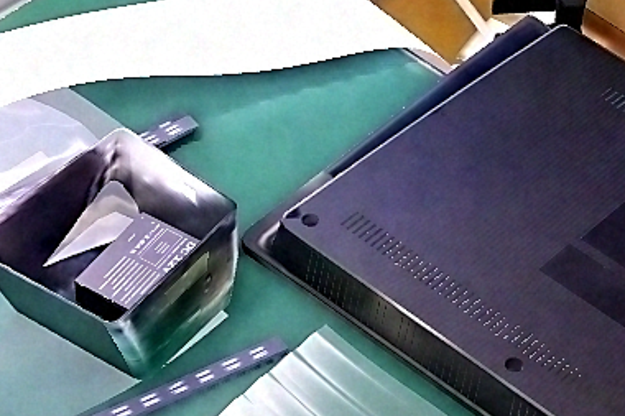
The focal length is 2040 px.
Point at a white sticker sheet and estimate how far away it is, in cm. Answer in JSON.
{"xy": [208, 33], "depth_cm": 146.6}
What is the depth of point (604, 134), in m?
1.382
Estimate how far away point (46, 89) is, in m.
1.364
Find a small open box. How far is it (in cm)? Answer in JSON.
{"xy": [79, 181], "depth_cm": 130.1}
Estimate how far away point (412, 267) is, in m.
1.274
